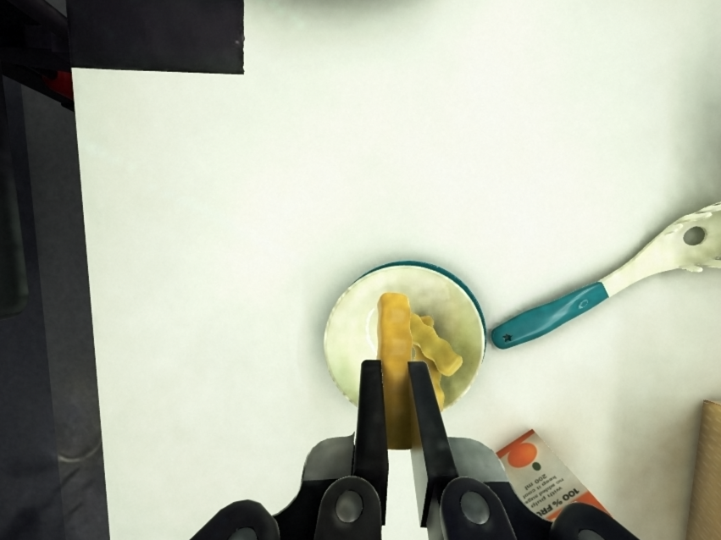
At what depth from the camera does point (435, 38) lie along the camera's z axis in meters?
0.164

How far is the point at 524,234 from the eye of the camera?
0.168m

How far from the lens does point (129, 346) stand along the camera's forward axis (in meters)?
0.186

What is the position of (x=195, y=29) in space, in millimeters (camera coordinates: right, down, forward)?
(-98, -145, 171)

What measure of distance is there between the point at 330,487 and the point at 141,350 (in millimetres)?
194

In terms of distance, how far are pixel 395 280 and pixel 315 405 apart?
0.339 ft

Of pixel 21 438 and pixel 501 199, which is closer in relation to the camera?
pixel 501 199

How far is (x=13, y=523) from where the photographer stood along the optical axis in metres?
1.089

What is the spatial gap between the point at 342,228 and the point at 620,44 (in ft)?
0.665

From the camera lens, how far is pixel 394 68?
0.166m

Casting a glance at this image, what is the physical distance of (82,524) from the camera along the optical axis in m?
1.075

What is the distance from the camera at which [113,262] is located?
18.3 cm

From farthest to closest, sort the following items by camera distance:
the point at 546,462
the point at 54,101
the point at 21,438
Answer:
the point at 21,438 → the point at 54,101 → the point at 546,462

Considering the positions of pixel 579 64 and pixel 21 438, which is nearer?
pixel 579 64

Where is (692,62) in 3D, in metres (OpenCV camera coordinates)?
(0.204, -0.127, 0.156)

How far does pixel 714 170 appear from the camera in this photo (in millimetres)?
159

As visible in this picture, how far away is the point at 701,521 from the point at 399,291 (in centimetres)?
25.7
